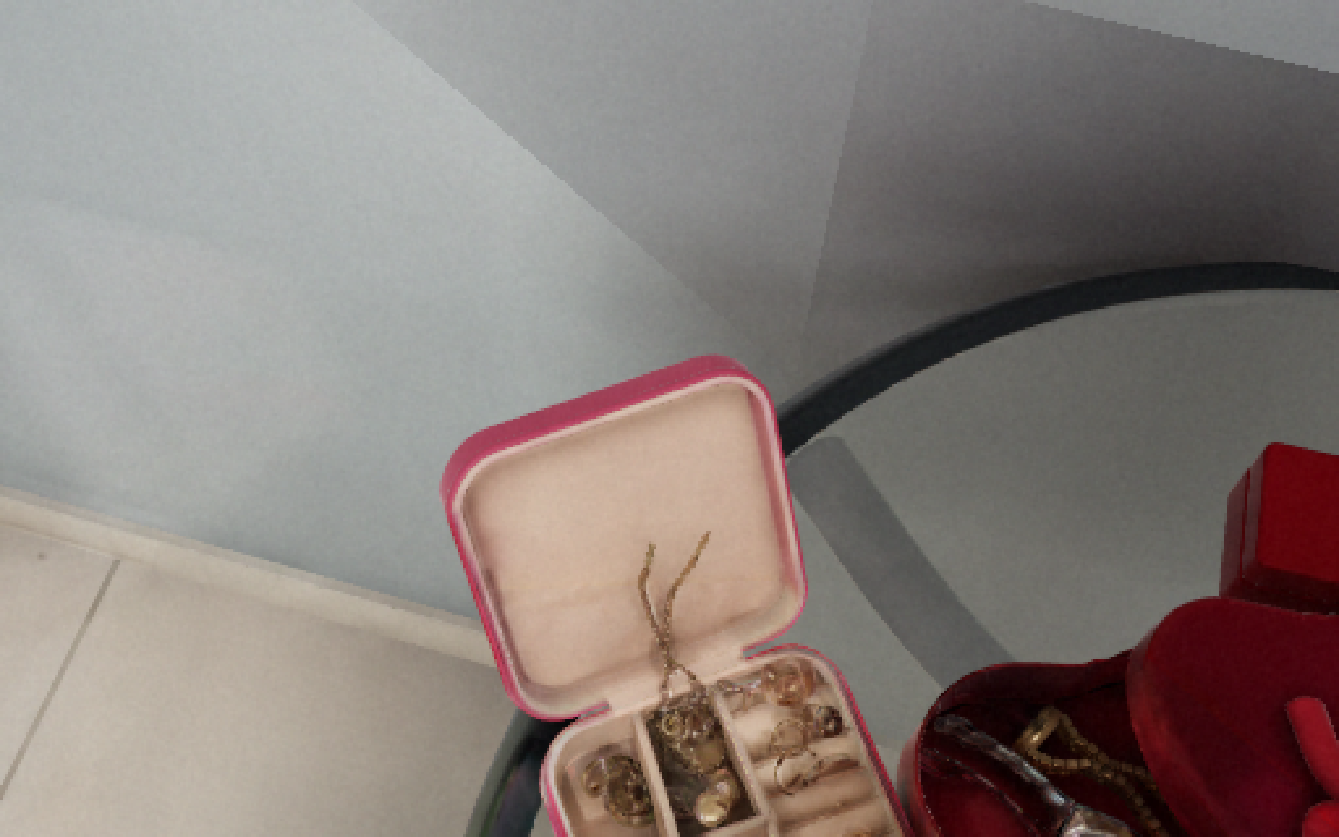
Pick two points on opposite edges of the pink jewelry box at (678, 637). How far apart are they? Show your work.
True span ≈ 11.0 cm
Endpoints: (507, 693), (807, 595)
Apparent span = √((807 − 507)² + (693 − 595)²) = 316 px
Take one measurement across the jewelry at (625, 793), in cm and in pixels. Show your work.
True span ≈ 2.9 cm
Endpoints: (593, 761), (653, 821)
Apparent span = √((653 − 593)² + (821 − 761)²) = 85 px
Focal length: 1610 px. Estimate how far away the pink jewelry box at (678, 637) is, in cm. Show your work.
Distance = focal length × true span ÷ apparent span = 1610 × 11.0 ÷ 316 = 56.0 cm
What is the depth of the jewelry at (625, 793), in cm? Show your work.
Distance = focal length × true span ÷ apparent span = 1610 × 2.9 ÷ 85 = 54.9 cm
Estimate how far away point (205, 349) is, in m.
1.04
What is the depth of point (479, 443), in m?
0.51
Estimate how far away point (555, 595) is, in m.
0.55
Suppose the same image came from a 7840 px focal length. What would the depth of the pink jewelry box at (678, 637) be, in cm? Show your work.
Distance = focal length × true span ÷ apparent span = 7840 × 11.0 ÷ 316 = 272.9 cm
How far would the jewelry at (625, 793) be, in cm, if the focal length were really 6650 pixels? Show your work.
Distance = focal length × true span ÷ apparent span = 6650 × 2.9 ÷ 85 = 226.9 cm
